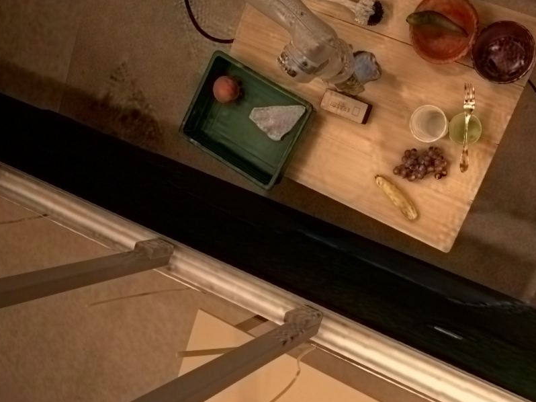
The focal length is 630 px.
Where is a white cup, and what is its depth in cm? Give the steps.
Location: (428, 128)
Edge pixels: (419, 106), (437, 139)
Size in pixels = sqrt((437 - 419)**2 + (139 - 106)**2) = 38 px
Actual size ~ 8.8 cm
Depth = focal length * actual size / size in pixels = 630 * 8.8 / 38 = 145.9 cm
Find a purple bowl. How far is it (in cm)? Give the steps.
Location: (496, 46)
Edge pixels: (480, 76), (527, 29)
Size in pixels = sqrt((527 - 480)**2 + (76 - 29)**2) = 66 px
Actual size ~ 14.3 cm
Depth = focal length * actual size / size in pixels = 630 * 14.3 / 66 = 136.5 cm
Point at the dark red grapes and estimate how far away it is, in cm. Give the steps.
Location: (412, 176)
Edge pixels: (396, 166), (445, 161)
Size in pixels = sqrt((445 - 396)**2 + (166 - 161)**2) = 49 px
Actual size ~ 12.5 cm
Depth = focal length * actual size / size in pixels = 630 * 12.5 / 49 = 160.7 cm
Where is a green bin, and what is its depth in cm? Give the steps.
Location: (262, 161)
Edge pixels: (195, 92), (296, 151)
Size in pixels = sqrt((296 - 195)**2 + (151 - 92)**2) = 117 px
Actual size ~ 33.2 cm
Depth = focal length * actual size / size in pixels = 630 * 33.2 / 117 = 178.8 cm
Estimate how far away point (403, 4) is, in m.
1.59
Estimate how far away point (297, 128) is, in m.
1.62
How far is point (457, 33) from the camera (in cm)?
153.2
